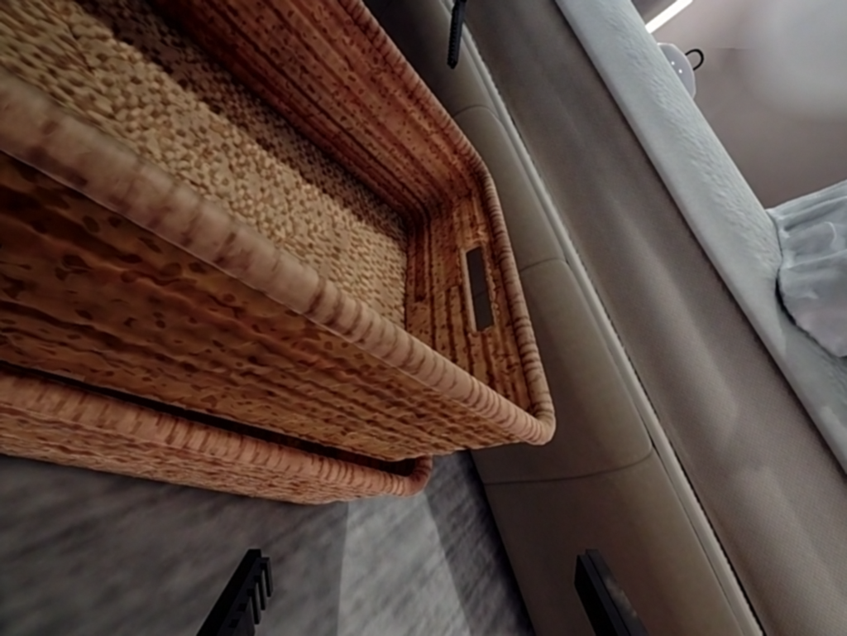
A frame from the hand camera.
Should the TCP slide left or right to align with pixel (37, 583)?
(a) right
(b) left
(b) left
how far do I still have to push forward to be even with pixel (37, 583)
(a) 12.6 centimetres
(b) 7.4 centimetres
(b) 7.4 centimetres
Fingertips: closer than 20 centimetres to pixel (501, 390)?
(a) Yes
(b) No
(a) Yes
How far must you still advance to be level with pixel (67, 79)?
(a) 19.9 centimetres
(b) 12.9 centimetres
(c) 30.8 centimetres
(b) 12.9 centimetres
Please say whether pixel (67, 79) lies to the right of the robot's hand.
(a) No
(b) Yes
(a) No
